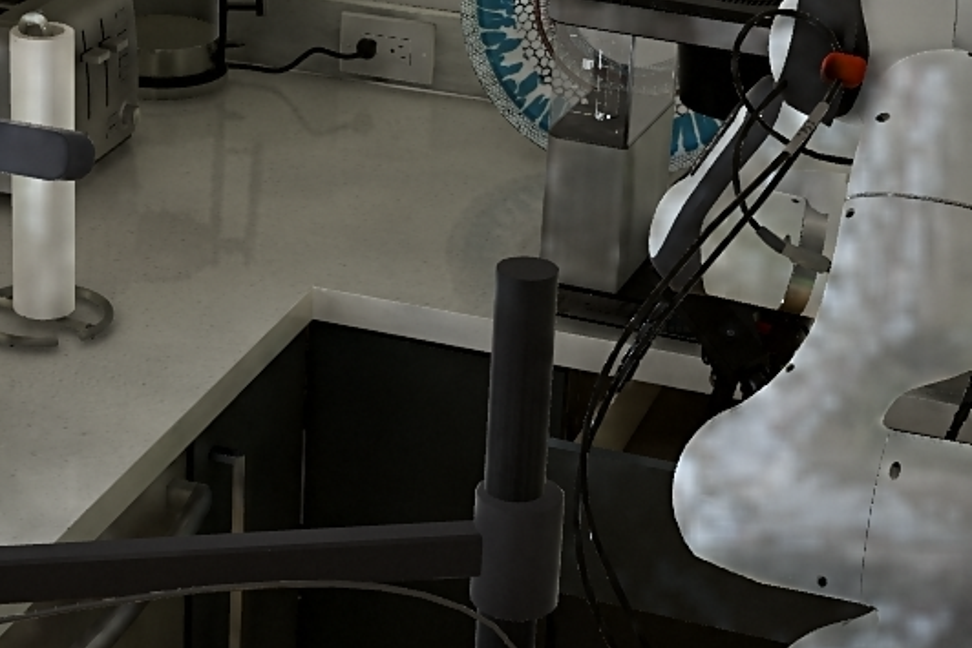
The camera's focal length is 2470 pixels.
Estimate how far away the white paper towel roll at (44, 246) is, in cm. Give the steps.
Physical size ≈ 5.9 cm
Edge pixels: (13, 246), (74, 246)
Size in pixels = 74 - 13 = 61 px
Distance = focal length * physical size / size in pixels = 2470 * 5.9 / 61 = 238.9 cm
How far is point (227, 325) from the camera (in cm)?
242.2
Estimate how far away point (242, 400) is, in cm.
241.0
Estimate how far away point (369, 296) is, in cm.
249.7
